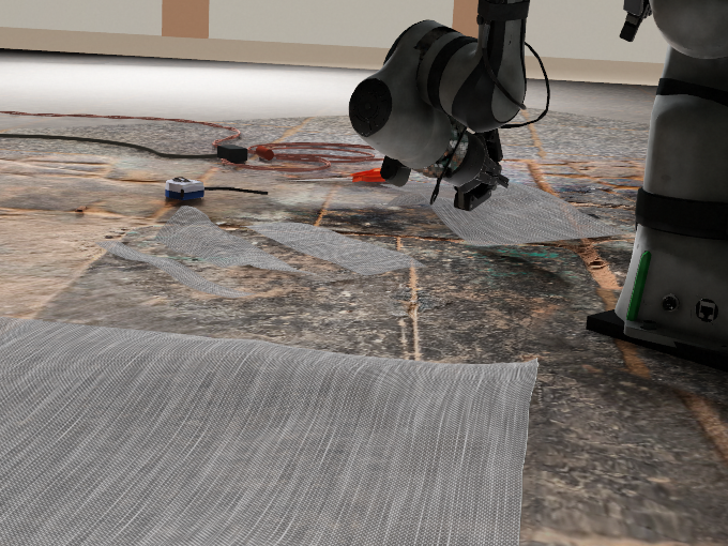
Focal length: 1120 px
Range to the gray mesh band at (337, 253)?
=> 56.8 in
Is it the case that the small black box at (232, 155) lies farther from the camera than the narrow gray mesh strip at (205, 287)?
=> yes
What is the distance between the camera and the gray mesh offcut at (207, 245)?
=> 55.7 in
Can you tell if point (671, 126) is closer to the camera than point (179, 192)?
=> yes
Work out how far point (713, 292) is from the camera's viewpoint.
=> 43.4 in
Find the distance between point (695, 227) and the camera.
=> 43.8 in
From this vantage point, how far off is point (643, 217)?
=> 45.4 in
